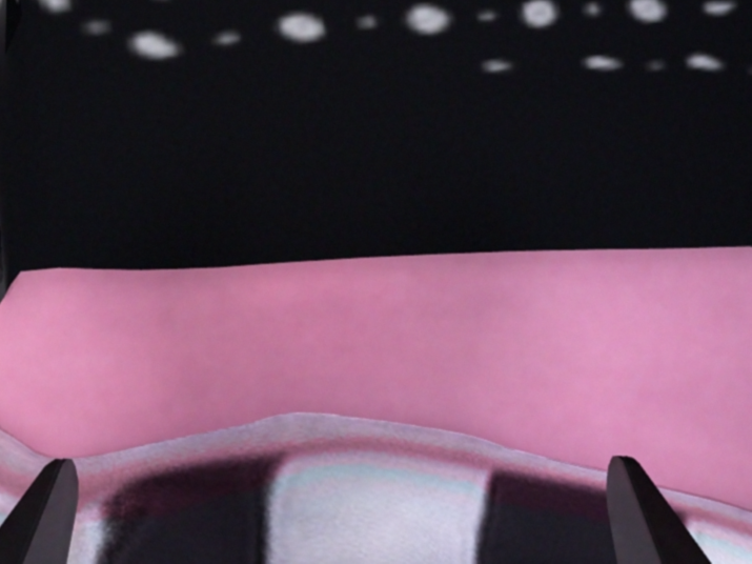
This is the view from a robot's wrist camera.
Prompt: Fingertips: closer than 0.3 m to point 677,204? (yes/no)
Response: Yes

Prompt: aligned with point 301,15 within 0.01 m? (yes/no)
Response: No

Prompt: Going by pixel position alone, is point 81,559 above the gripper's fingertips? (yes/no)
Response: No

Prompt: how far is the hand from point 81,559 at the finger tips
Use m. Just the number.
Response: 0.132

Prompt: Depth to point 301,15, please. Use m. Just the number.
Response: 0.223

